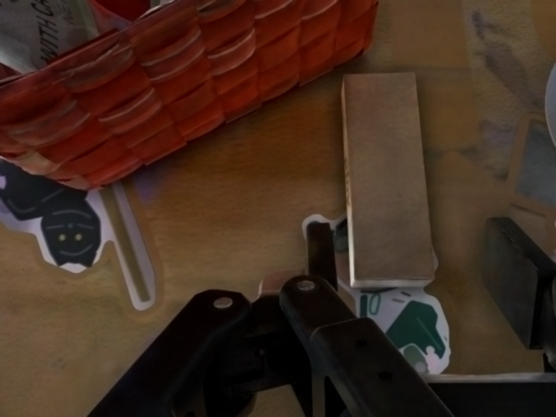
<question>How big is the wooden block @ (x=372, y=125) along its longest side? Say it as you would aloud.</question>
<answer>eight centimetres</answer>
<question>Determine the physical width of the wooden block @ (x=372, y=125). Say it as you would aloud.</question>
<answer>three centimetres</answer>
